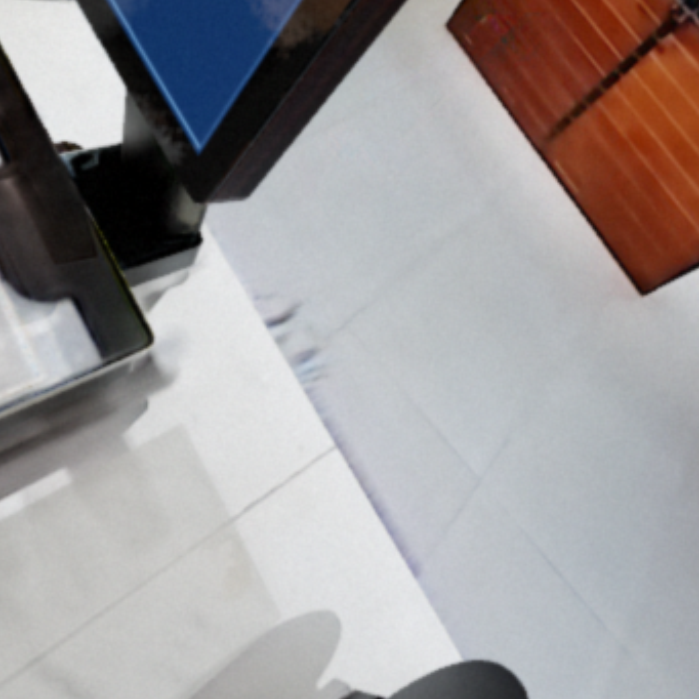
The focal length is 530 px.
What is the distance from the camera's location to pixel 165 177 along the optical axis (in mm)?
458

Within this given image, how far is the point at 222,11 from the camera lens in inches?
8.20

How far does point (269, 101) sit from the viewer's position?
0.21m

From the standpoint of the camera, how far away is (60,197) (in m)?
0.41

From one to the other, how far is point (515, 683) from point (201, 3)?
43.1 cm

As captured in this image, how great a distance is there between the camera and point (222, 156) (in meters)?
0.24

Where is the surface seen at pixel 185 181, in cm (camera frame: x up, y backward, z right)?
(9.4, -25.9, -8.3)

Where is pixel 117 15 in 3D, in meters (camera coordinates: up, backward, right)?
(0.183, -0.251, -0.121)

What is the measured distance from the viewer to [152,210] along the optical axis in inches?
20.43

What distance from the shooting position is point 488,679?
1.329 ft

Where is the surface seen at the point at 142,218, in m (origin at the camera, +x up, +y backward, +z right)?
(0.151, -0.521, -0.207)

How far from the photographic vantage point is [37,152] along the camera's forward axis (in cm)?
41.5

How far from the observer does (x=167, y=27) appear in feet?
0.76
